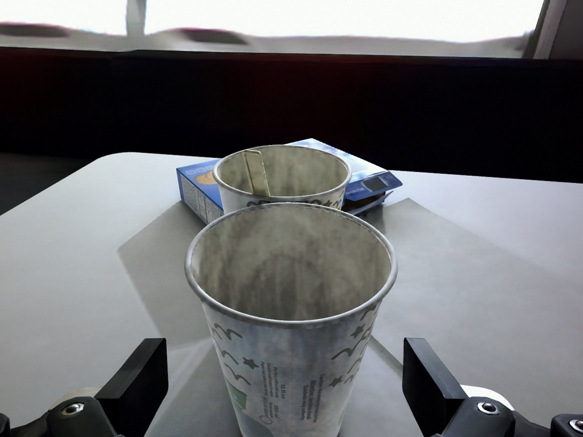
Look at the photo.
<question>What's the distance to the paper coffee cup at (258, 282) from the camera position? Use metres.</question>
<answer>The paper coffee cup at (258, 282) appears at a camera distance of 0.212m.</answer>
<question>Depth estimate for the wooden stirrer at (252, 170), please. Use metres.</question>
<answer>Measured from the camera, the wooden stirrer at (252, 170) is 0.190m away.</answer>
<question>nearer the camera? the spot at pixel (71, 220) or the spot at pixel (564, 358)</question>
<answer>In this photo, of the spot at pixel (71, 220) and the spot at pixel (564, 358), the one closer to the camera is the spot at pixel (564, 358).</answer>
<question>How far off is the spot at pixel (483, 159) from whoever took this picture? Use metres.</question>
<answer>In camera coordinates, the spot at pixel (483, 159) has a depth of 1.031m.</answer>
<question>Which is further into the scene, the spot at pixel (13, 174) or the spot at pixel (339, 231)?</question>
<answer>Depth comparison of the spot at pixel (13, 174) and the spot at pixel (339, 231): the farther is the spot at pixel (13, 174).</answer>
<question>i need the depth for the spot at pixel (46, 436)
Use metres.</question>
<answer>The estimated depth of the spot at pixel (46, 436) from the camera is 0.089m.</answer>
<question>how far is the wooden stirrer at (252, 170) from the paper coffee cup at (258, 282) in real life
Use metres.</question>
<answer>Taking depth into account, the paper coffee cup at (258, 282) and the wooden stirrer at (252, 170) are 0.064m apart.</answer>
